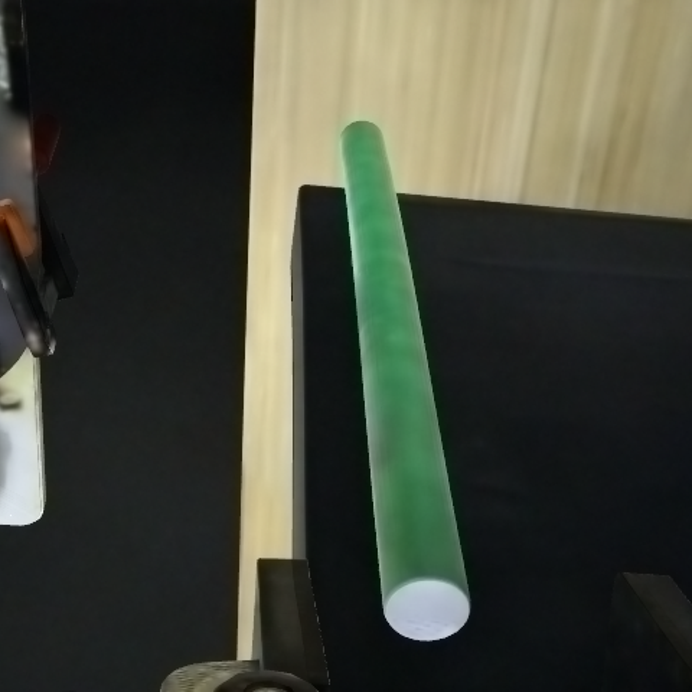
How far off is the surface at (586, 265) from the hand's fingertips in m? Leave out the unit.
0.205
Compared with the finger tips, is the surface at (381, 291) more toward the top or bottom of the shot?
top
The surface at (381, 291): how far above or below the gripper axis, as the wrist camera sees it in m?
up by 0.032
